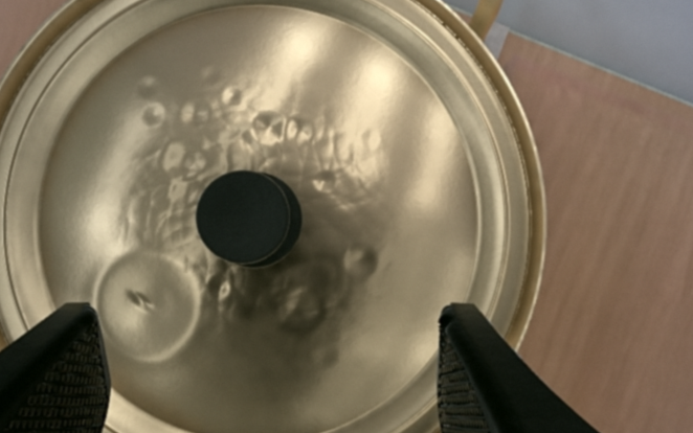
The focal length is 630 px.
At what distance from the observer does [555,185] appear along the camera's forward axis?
25.8 centimetres

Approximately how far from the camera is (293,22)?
191 millimetres

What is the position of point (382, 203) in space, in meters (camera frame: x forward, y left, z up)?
(0.183, -0.011, 0.004)

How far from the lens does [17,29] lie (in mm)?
255

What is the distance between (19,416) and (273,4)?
143 mm

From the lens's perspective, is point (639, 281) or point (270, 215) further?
point (639, 281)

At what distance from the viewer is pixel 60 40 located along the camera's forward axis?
0.610 ft

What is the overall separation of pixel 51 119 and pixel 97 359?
4.14 inches

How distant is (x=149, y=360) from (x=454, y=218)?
0.10 metres

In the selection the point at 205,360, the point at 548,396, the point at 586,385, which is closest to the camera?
the point at 548,396

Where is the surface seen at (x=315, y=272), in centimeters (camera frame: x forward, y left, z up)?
(18.1, 0.9, -1.6)

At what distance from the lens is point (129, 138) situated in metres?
0.18

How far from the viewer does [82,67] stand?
188 millimetres

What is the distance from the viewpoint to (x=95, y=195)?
184mm

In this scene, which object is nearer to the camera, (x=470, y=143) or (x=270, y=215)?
(x=270, y=215)

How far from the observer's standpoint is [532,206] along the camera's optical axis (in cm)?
18.8

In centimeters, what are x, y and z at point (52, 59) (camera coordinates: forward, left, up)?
(18.6, 8.8, 4.7)

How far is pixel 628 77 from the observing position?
261mm

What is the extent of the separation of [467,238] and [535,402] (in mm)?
110

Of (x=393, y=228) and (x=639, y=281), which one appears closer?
(x=393, y=228)

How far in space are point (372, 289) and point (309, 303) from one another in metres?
0.02

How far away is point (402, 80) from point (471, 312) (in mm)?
102

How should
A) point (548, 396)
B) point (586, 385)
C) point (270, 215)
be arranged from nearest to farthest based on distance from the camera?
point (548, 396)
point (270, 215)
point (586, 385)
